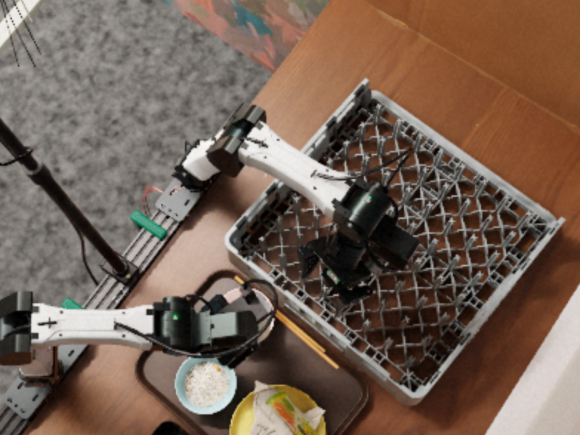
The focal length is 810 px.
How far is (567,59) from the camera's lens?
160.0 centimetres

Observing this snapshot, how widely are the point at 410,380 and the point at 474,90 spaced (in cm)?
65.2

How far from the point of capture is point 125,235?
8.211ft

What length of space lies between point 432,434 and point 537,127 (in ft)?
2.268

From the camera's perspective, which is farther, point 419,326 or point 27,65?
point 27,65

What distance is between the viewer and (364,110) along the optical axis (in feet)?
5.807

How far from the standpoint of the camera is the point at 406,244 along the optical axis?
1282 mm

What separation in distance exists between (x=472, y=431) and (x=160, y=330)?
0.690m

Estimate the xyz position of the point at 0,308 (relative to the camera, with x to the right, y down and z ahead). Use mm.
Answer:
(-440, 138, 1209)

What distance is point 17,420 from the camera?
156.5 cm

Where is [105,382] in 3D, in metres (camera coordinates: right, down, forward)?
(-0.372, 0.333, 1.607)

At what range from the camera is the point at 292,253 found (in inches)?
66.44

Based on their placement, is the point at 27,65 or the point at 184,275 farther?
the point at 27,65

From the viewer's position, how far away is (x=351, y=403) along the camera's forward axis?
1.582 meters

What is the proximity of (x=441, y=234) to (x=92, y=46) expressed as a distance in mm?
1553

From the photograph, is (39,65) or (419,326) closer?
(419,326)

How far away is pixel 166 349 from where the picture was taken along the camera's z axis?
1225 millimetres
